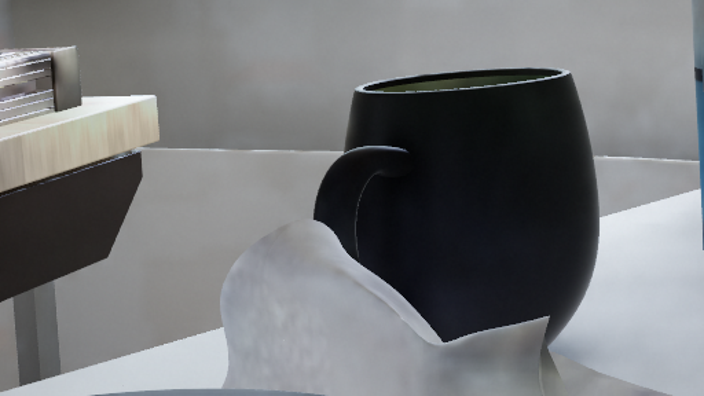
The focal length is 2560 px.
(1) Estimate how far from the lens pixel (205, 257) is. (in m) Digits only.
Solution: 2.48
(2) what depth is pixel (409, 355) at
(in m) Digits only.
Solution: 0.80
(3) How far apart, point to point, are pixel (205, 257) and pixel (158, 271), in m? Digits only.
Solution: 0.06
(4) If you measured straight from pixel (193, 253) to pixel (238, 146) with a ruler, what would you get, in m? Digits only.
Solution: 0.12
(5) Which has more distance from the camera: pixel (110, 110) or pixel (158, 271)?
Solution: pixel (158, 271)
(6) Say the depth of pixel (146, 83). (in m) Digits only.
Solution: 2.51
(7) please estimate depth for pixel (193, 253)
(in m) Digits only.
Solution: 2.49
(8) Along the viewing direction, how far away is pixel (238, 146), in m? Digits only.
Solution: 2.45
